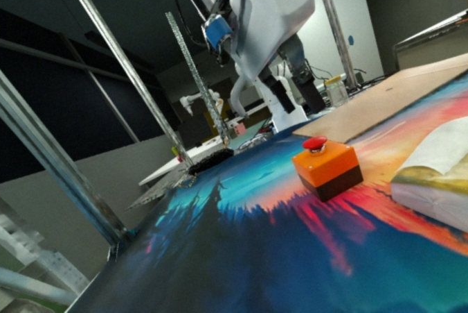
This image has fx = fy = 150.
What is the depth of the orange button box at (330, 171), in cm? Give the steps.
Actual size ≈ 9.6 cm
Edges: (312, 137), (342, 192)
Apparent size = √((342 − 312)² + (192 − 137)²) = 63 px
Distance = focal length × actual size / apparent size = 150 × 9.6 / 63 = 22.9 cm
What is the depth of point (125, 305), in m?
0.234
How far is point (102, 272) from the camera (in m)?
0.331
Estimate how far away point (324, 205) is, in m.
0.235
